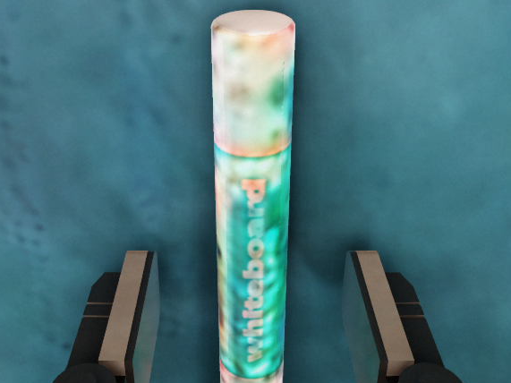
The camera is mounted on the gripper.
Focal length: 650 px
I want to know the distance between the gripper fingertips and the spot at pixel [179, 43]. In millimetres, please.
That's about 63 millimeters.
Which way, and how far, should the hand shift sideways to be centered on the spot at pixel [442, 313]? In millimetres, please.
Just about 51 millimeters to the right.
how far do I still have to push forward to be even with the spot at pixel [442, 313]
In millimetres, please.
Around 9 millimeters to go.
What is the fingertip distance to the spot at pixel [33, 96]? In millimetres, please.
I'd put it at 69 millimeters.
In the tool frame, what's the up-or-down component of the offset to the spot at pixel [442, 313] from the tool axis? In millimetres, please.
Moving 15 millimeters down aligns it.
